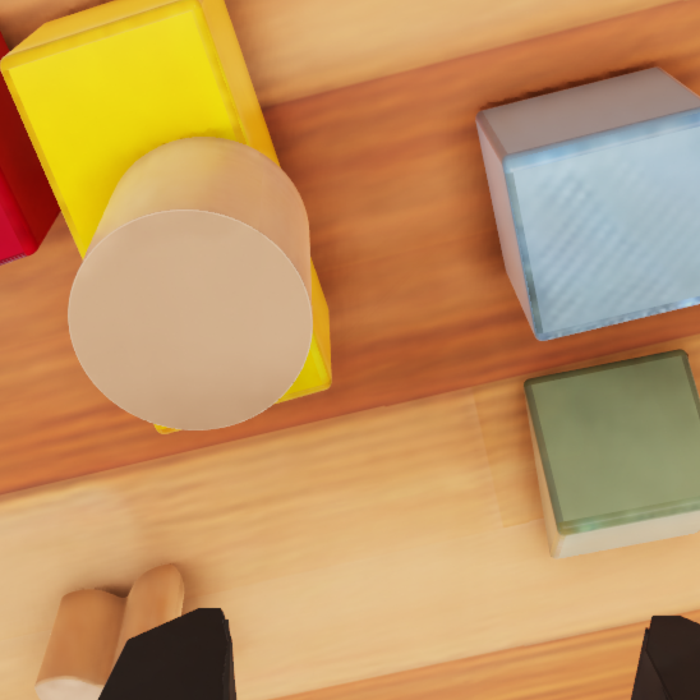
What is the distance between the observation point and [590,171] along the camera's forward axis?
156mm

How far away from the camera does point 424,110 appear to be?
18.1 cm

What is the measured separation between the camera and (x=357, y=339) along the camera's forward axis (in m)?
0.198

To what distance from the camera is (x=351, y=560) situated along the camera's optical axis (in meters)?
0.219

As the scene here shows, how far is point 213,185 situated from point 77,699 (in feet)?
0.362

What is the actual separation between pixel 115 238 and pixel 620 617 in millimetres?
147

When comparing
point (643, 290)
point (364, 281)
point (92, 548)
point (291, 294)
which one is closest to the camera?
point (291, 294)

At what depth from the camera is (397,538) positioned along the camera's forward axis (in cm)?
21.8

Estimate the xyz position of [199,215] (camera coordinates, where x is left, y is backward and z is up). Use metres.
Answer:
(0.017, -0.125, 0.015)

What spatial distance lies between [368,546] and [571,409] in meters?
0.049

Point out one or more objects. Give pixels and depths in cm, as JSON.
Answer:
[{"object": "wooden cylinder", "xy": [178, 291], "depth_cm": 12.9}, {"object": "blue cube", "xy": [625, 217], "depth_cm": 15.9}, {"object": "yellow block", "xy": [124, 101], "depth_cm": 14.9}]

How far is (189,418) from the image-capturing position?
136 millimetres

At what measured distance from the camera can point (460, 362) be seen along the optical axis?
201mm

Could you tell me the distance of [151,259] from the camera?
0.416 ft

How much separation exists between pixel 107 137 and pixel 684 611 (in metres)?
0.150

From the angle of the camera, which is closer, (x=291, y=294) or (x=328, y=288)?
(x=291, y=294)

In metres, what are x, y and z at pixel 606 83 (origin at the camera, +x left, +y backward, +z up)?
(-0.040, -0.175, 0.042)
